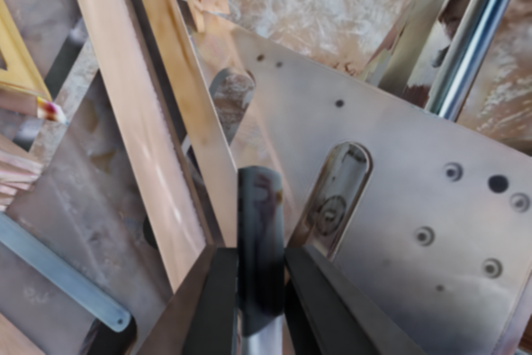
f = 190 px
Question: Using the camera on my hand, how far up or down is the yellow triangle square at column 34, row 99 from where I point? Use a full sentence.
Answer: In the tool frame, the up-or-down offset from the tool line to the yellow triangle square at column 34, row 99 is 9.4 cm up.

Question: How far is the light brown wooden strip at column 160, row 147 displaced sideways from the gripper fingers? Use a full sentence.
Answer: Centering the tool tip on the light brown wooden strip at column 160, row 147 calls for a sideways translation of 7.1 cm to the left.

Question: Determine whether the chrome rod at column 473, row 40 or the blue-grey ruler at column 103, row 301 is closer to the gripper's fingertip. Use a full sentence.
Answer: In the comparison of the chrome rod at column 473, row 40 and the blue-grey ruler at column 103, row 301, the gripper's nearest is the blue-grey ruler.

Question: What's the approach distance from the fingertips to the light brown wooden strip at column 160, row 147? Use a full sentence.
Answer: Moving straight along its axis, the tool tip reaches the level of the light brown wooden strip at column 160, row 147 after 8.6 cm.

Question: How far must the arm move sideways so the gripper is aligned with the yellow triangle square at column 34, row 99? Use a full sentence.
Answer: The lateral shift required before the jaws line up with the yellow triangle square at column 34, row 99 is 18.3 cm to the left.

Question: you need to point at the light brown wooden strip at column 160, row 147 - up or down in your camera picture? Use a full sentence.
Answer: In the wrist camera image, pointing straight at the light brown wooden strip at column 160, row 147 requires the gripper to move up.

